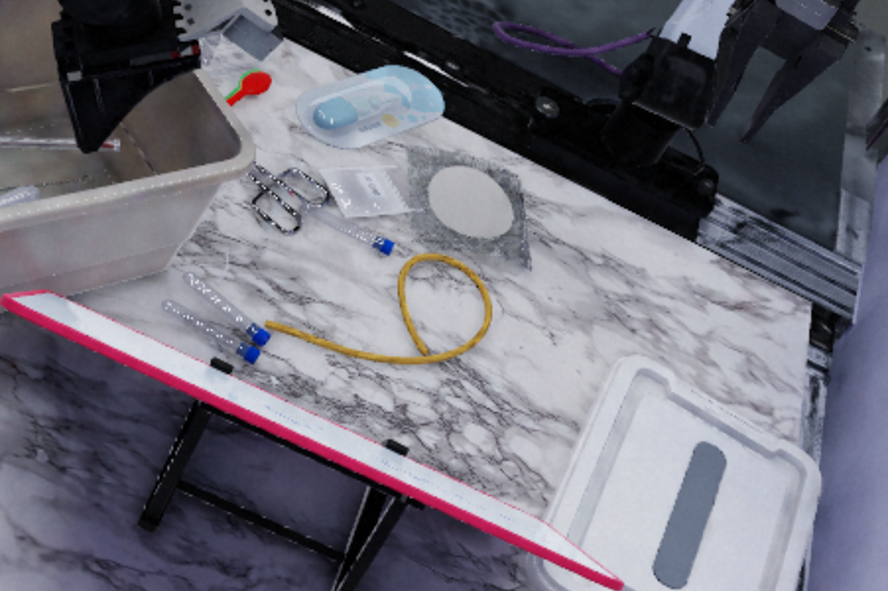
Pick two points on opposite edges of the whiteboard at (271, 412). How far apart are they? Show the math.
Actual size ≈ 41.9 cm
Endpoints: (13, 293), (606, 567)
Size in the image = √((606 - 13)² + (567 - 293)²) = 653 px
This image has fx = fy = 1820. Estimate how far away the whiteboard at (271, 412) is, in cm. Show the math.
Depth = focal length · actual size / size in the image = 1820 · 41.9 / 653 = 116.8 cm
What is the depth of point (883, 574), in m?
1.471
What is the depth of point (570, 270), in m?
1.671
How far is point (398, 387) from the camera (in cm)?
148.1
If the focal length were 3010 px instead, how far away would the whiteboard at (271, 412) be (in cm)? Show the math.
Depth = focal length · actual size / size in the image = 3010 · 41.9 / 653 = 193.1 cm
